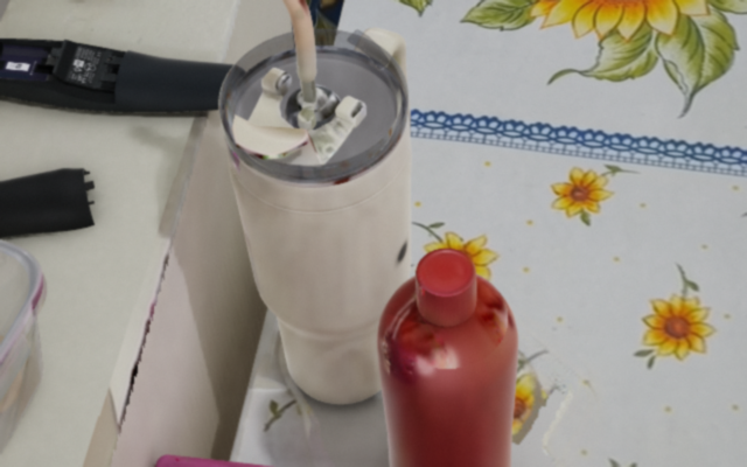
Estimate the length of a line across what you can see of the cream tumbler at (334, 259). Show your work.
True span: about 9.7 cm
Endpoints: (254, 276), (410, 244)
Span in the image = sqrt((410 - 254)^2 + (276 - 244)^2) = 159 px
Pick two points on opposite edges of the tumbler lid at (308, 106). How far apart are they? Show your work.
True span: about 10.4 cm
Endpoints: (218, 106), (408, 106)
Span in the image = 408 - 218 = 190 px
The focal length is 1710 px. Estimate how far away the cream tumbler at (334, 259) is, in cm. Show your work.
Distance from the camera = focal length * true span / span in the image = 1710 * 9.7 / 159 = 104.3 cm
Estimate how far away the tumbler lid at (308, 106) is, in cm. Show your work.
Distance from the camera = focal length * true span / span in the image = 1710 * 10.4 / 190 = 93.6 cm
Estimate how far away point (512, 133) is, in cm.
126.2
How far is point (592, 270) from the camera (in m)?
1.183
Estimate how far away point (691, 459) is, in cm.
109.0
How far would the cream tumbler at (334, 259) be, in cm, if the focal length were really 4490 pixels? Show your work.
Distance from the camera = focal length * true span / span in the image = 4490 * 9.7 / 159 = 273.9 cm
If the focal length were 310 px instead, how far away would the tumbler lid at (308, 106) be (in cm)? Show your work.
Distance from the camera = focal length * true span / span in the image = 310 * 10.4 / 190 = 17.0 cm
